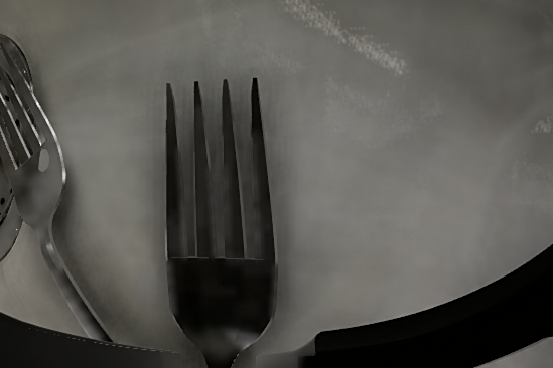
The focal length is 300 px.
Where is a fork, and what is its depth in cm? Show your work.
Location: (241, 285)
Endpoints: (165, 260), (277, 258)
Size in the image = √((277 − 165)² + (260 − 258)²) = 112 px
Physical size ≈ 3.1 cm
Distance = focal length × physical size ÷ size in the image = 300 × 3.1 ÷ 112 = 8.3 cm
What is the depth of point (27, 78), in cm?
9.0
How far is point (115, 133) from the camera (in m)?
0.08
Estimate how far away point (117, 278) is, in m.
0.09
